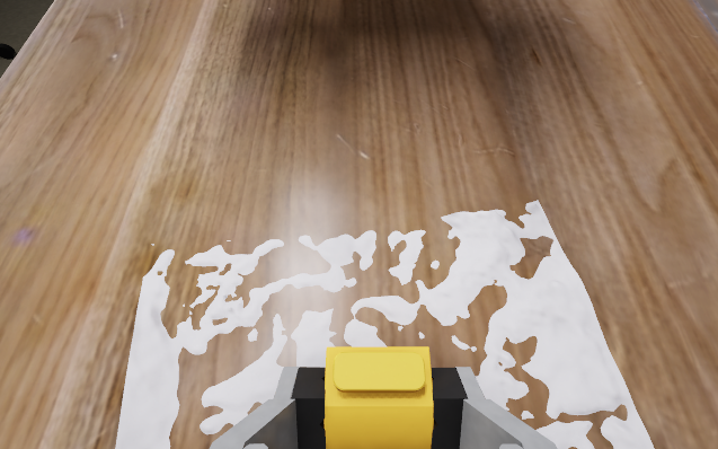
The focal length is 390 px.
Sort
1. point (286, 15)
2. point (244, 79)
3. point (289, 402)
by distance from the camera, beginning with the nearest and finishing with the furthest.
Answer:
point (289, 402), point (244, 79), point (286, 15)

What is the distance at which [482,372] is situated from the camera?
15.2 centimetres

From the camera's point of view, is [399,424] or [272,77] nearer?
[399,424]

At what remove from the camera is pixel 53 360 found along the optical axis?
6.12 inches

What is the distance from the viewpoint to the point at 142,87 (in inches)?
9.19

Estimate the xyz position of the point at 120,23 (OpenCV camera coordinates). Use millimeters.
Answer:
(-163, -138, 265)

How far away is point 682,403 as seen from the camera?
0.479 ft

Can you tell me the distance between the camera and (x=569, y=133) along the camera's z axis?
8.39 inches

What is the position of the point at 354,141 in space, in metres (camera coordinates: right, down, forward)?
(-0.002, -0.045, 0.211)

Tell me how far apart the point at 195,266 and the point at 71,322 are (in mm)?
53

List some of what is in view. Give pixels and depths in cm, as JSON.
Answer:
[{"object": "white tissue paper", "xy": [488, 249], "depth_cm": 17.5}]

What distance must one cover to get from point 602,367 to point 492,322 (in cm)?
4.4

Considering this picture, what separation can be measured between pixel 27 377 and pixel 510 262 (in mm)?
204

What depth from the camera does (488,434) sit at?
0.333ft

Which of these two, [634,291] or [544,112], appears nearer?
[634,291]

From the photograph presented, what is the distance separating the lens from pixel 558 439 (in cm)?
14.0

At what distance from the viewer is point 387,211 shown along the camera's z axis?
0.620ft
